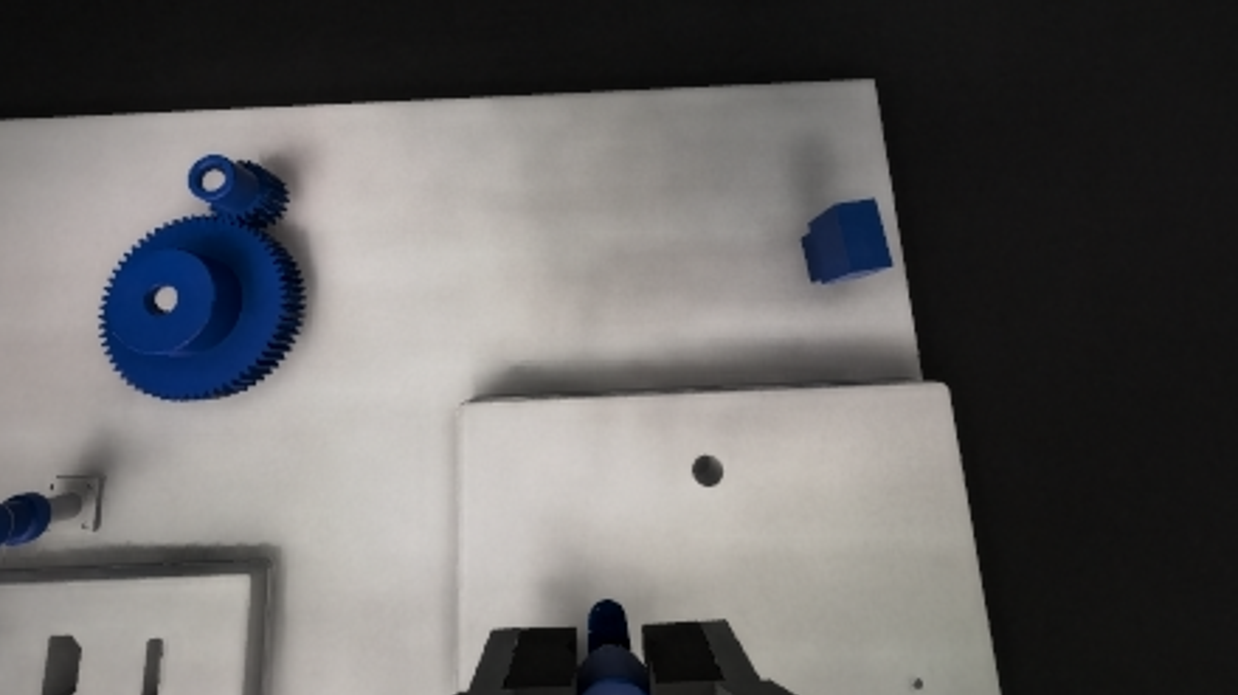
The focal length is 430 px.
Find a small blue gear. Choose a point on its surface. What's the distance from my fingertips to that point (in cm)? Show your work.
Where the fingertips would meet: pixel (610, 662), depth ≈ 7.6 cm
Small blue gear: pixel (260, 201), depth ≈ 14.6 cm
Forward = object depth - fingertip depth = 14.6 - 7.6 = 7.0 cm
Right of the fingertips ≈ -11.6 cm
Down from the fingertips ≈ -10.0 cm
Total distance = √(forward² + right² + down²) = √(7.0² + (-11.6)² + (-10.0)²) = 16.8 cm
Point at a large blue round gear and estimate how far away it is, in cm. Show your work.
Position in the image: (218, 260)
Edge pixels: (107, 278), (294, 341)
Apparent size = √((294 - 107)² + (341 - 278)²) = 197 px
True size ≈ 6.4 cm
Depth = focal length · true size / apparent size = 430 · 6.4 / 197 = 14.0 cm
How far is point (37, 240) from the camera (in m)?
0.15
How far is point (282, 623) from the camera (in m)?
0.13
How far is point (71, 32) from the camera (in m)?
0.17
